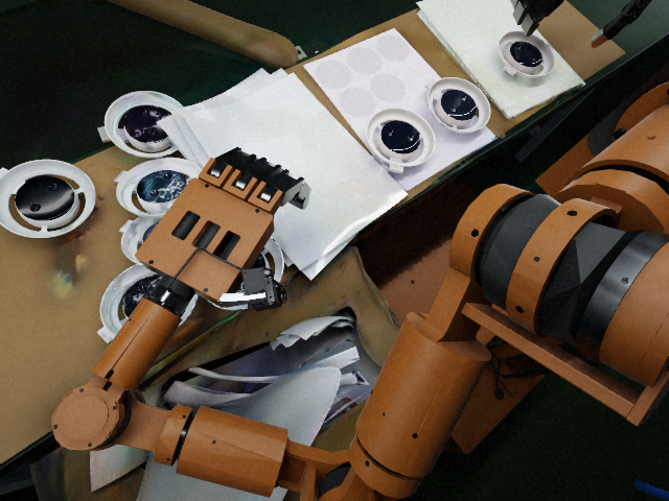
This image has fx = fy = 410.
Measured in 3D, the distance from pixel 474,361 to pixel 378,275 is 33 in.
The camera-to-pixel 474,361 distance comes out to 13 in.
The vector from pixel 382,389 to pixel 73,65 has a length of 36 in.
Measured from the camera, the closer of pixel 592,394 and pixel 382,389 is pixel 592,394.
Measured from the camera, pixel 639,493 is 54 in away.
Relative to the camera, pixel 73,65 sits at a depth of 33 in.
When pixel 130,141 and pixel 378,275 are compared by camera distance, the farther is pixel 378,275.
